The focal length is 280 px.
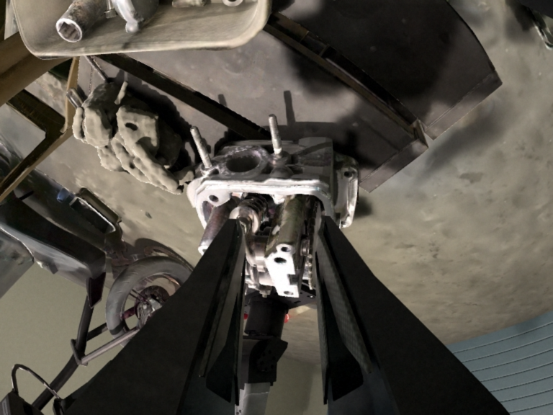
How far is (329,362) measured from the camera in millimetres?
78

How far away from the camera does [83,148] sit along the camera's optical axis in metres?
0.772

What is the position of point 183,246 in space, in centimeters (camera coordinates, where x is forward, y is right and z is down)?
(113.6, -39.3, 16.7)

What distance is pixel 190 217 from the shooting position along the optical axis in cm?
95.4

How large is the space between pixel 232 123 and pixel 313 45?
28.9cm

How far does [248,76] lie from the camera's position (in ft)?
0.624

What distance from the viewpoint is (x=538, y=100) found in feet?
1.241

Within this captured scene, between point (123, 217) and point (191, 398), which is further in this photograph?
point (123, 217)

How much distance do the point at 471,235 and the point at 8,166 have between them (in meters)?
2.078

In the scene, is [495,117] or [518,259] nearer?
[495,117]

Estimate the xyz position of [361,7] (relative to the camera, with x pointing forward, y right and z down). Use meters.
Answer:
(0.136, 0.053, -0.123)

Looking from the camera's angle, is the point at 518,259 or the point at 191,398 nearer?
the point at 191,398

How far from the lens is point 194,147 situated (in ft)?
0.836

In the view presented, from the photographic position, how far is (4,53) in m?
0.198

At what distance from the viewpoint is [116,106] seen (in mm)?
194

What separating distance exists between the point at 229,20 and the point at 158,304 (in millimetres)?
1152

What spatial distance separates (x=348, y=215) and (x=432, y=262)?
2.682ft
